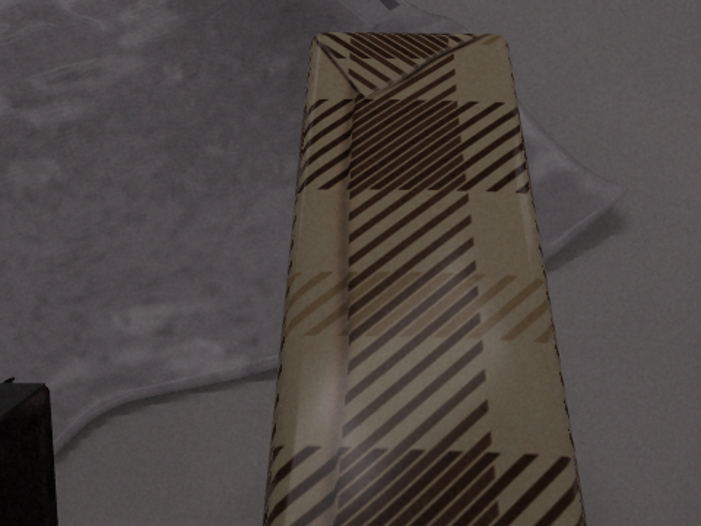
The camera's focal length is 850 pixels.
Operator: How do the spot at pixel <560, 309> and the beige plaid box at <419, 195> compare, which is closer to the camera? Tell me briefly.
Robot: The beige plaid box at <419, 195>.
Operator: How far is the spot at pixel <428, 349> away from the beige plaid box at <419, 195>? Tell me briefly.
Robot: Estimated: 2cm.
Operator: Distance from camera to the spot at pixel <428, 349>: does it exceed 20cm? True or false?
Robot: false
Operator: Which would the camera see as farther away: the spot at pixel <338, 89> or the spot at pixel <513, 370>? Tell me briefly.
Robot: The spot at pixel <338, 89>, I'd say.
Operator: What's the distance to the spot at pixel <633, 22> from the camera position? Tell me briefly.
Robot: The spot at pixel <633, 22> sits about 30cm away.
